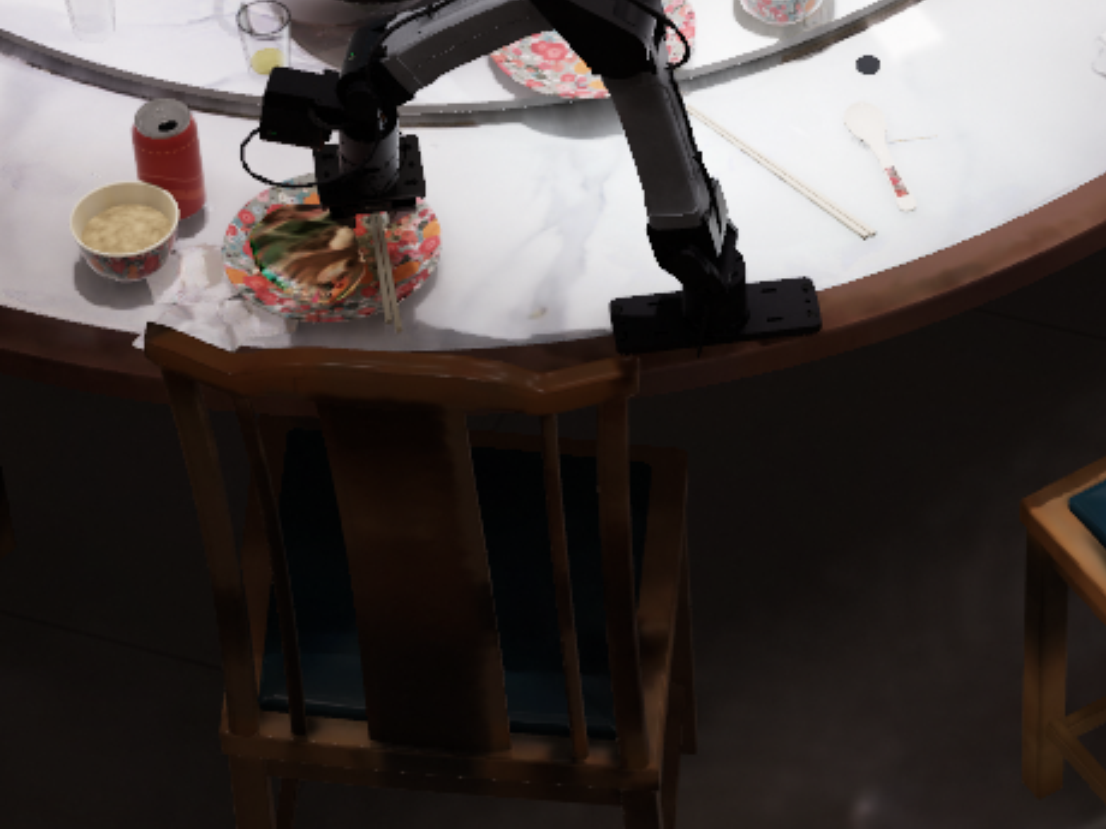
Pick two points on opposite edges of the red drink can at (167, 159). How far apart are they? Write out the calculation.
True size ≈ 6.5 cm
Opposite edges: (134, 164), (201, 154)
Apparent size = sqrt((201 - 134)^2 + (164 - 154)^2) = 68 px
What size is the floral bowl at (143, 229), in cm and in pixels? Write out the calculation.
True size ≈ 10.8 cm
Opposite edges: (70, 230), (177, 230)
Apparent size = 177 - 70 = 107 px
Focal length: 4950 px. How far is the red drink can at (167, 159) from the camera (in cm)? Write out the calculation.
Depth = focal length * true size / apparent size = 4950 * 6.5 / 68 = 473.2 cm
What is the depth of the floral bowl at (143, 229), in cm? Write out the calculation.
Depth = focal length * true size / apparent size = 4950 * 10.8 / 107 = 499.6 cm
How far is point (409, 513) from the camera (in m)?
4.504
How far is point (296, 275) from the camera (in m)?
4.800
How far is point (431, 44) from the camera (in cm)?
453.2
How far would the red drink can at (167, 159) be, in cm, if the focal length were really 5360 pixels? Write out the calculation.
Depth = focal length * true size / apparent size = 5360 * 6.5 / 68 = 512.4 cm
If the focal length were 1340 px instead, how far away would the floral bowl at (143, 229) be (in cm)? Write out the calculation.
Depth = focal length * true size / apparent size = 1340 * 10.8 / 107 = 135.3 cm
